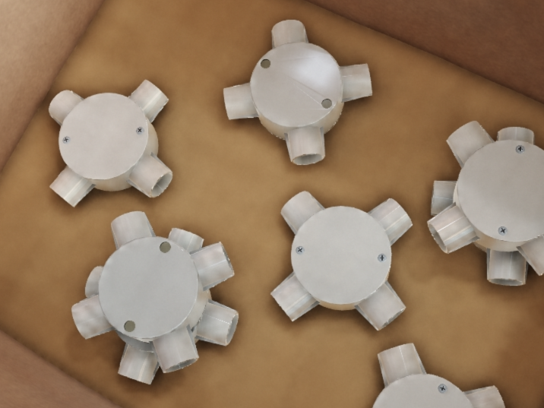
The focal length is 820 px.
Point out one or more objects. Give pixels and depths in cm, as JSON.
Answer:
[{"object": "junction box", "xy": [513, 213], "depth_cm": 47.5}]

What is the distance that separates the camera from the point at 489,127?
1.805ft

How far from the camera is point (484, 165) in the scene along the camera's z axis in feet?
1.589

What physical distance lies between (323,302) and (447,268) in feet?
0.283

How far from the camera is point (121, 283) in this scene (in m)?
0.491

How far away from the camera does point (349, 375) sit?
20.36 inches

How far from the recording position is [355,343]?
52.2 cm

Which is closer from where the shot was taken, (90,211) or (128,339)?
(128,339)

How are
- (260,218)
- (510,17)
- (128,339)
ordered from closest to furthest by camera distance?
(510,17), (128,339), (260,218)

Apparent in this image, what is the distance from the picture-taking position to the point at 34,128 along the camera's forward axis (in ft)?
1.937

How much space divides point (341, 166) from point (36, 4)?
23.1 centimetres

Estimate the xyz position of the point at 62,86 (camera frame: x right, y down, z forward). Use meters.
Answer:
(-0.153, -0.086, 0.597)

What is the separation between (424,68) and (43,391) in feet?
1.073

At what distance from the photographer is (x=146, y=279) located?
1.608ft

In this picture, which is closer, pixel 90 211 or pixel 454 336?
pixel 454 336

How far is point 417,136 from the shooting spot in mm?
554

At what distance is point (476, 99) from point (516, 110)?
1.07 inches

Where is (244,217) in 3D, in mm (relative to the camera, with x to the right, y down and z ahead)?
(-19, 9, 553)
